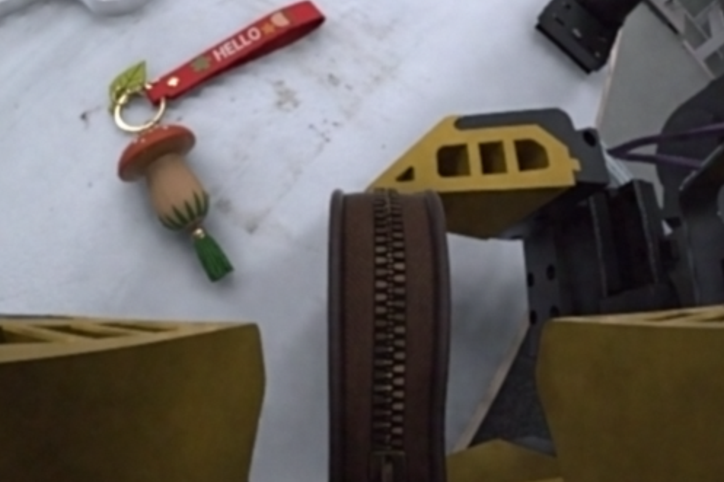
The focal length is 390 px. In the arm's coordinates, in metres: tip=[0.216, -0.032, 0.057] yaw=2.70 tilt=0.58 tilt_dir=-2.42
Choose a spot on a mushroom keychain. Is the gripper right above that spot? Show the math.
Mushroom keychain: pixel (155, 160)
Where the gripper would land: (398, 350)
Error right in the image ≈ -0.082 m
Error up in the image ≈ 0.072 m
Image right, in the arm's axes = (cos(yaw), sin(yaw)) = (cos(2.70), sin(2.70)) = (-0.904, 0.427)
Image up, in the arm's axes = (-sin(yaw), cos(yaw)) = (-0.427, -0.904)
Move = error right × image right + error up × image up = -0.082 × (-0.904, 0.427) + 0.072 × (-0.427, -0.904) = (0.043, -0.100) m
Goal = tip + move = (0.216, -0.032) + (0.043, -0.100) = (0.259, -0.132) m
Length of the move = √(0.043² + (-0.100)²) = 0.109 m
Lined up (within 0.02 m)? 0.109 ≥ 0.02, so no
